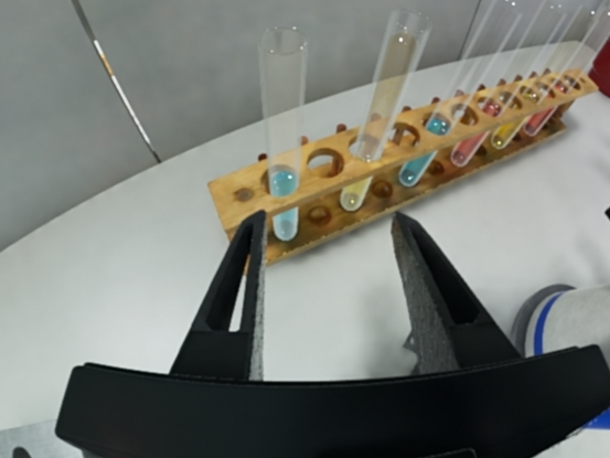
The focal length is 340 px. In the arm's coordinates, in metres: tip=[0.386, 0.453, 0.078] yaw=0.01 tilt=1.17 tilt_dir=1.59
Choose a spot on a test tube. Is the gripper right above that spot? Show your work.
Test tube: pixel (279, 99)
Spot straight below the gripper: (320, 306)
Gap right in the picture: about -0.019 m
Gap up in the picture: about 0.042 m
Picture right, in the arm's axes = (cos(yaw), sin(yaw)) = (cos(0.01), sin(0.01)) = (1.000, 0.010)
Picture up, in the arm's axes = (-sin(yaw), cos(yaw)) = (-0.010, 1.000)
Move = gap right * picture right + gap up * picture up = -0.019 * (1.000, 0.010) + 0.042 * (-0.010, 1.000) = (-0.019, 0.042) m
Target = tip + move = (0.386, 0.453) + (-0.019, 0.042) = (0.367, 0.495) m
Length of the move = sqrt((-0.019)^2 + 0.042^2) = 0.046 m
Lined up (within 0.02 m)? 0.046 >= 0.02, so no
